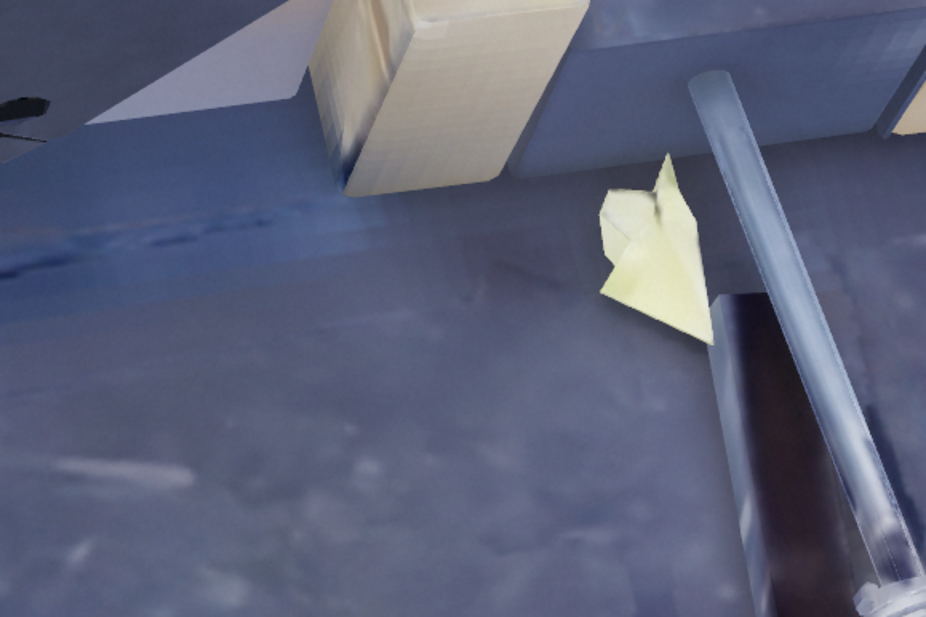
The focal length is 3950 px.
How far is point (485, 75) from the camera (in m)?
0.517
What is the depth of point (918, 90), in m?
0.555
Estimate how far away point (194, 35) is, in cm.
33.8
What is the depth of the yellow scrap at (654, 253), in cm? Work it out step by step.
Real size ≈ 1.3 cm
Edges: (610, 260), (700, 247)
Size in the image = sqrt((700 - 610)^2 + (260 - 247)^2) = 91 px
Distance from the camera = focal length * real size / size in the image = 3950 * 1.3 / 91 = 56.4 cm
